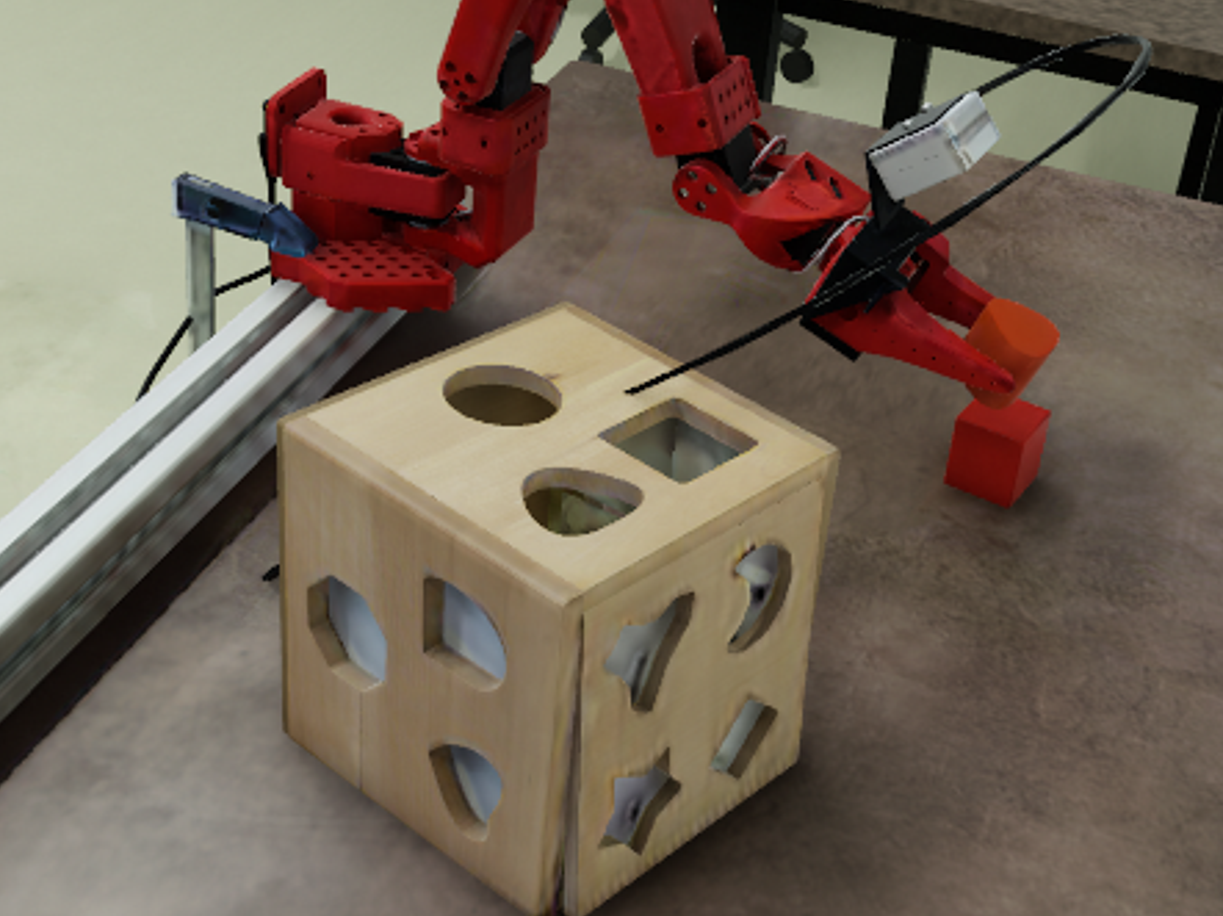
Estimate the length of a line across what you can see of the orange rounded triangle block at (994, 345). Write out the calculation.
Physical size ≈ 3.6 cm
Edges: (971, 328), (1034, 376)
Size in pixels = √((1034 − 971)² + (376 − 328)²) = 79 px
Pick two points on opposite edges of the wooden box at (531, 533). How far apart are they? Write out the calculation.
Physical size ≈ 19.3 cm
Edges: (347, 780), (666, 354)
Size in pixels = √((666 − 347)² + (780 − 354)²) = 532 px
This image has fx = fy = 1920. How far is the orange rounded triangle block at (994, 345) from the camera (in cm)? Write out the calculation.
Depth = focal length × physical size ÷ size in pixels = 1920 × 3.6 ÷ 79 = 87.5 cm
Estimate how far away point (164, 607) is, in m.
0.774
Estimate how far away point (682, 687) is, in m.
0.662
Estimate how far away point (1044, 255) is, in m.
1.172
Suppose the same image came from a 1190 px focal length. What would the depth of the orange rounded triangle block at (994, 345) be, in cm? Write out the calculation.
Depth = focal length × physical size ÷ size in pixels = 1190 × 3.6 ÷ 79 = 54.2 cm
